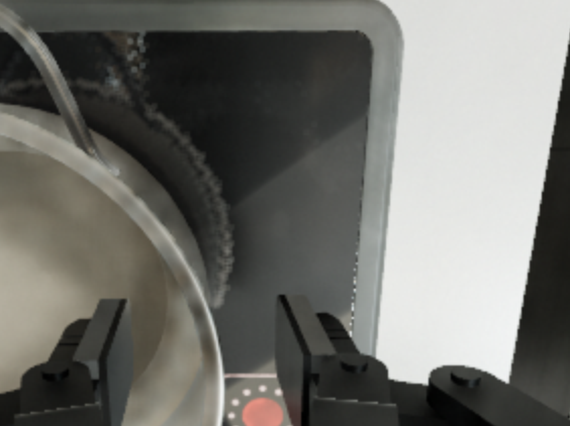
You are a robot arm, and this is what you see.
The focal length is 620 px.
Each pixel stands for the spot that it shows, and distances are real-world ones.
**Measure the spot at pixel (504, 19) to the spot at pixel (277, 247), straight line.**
81mm

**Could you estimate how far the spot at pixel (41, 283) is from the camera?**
174mm

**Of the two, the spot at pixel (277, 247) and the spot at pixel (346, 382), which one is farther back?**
the spot at pixel (277, 247)

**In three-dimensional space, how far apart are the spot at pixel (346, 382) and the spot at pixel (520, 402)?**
28mm

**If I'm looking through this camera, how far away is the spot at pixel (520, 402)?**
103mm

